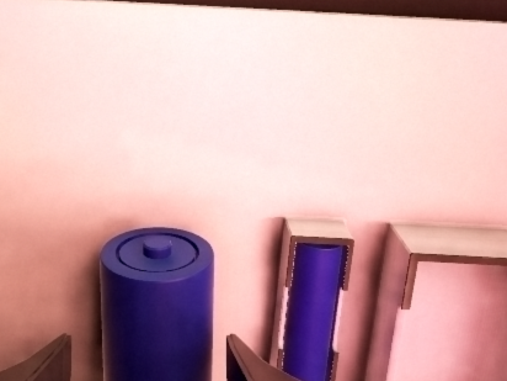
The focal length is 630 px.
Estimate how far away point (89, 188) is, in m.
0.194
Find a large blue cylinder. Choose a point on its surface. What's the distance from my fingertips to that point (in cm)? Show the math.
Where the fingertips would meet: pixel (148, 355), depth ≈ 18.2 cm
Large blue cylinder: pixel (149, 285), depth ≈ 16.6 cm
Ahead = object depth − fingertip depth = 16.6 − 18.2 = -1.6 cm
Right of the fingertips ≈ 0.1 cm
Down from the fingertips ≈ -2.4 cm
Straight-line distance = √(ahead² + right² + down²) = √((-1.6)² + 0.1² + (-2.4)²) = 2.9 cm
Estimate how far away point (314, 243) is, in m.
0.183
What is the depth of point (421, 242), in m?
0.183
